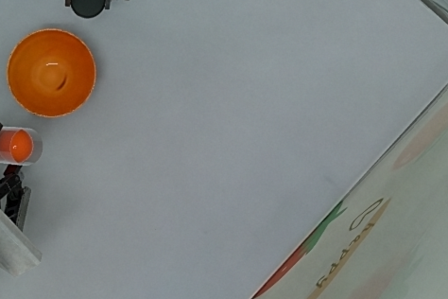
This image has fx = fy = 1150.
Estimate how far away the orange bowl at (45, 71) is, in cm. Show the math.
True size ~ 11.6 cm
Edge pixels: (51, 28), (51, 117)
Size in the image = 117 - 28 = 89 px
Distance = focal length * true size / size in the image = 1150 * 11.6 / 89 = 149.9 cm
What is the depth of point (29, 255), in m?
1.26
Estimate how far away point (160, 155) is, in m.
1.54
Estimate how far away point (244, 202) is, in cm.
154.2
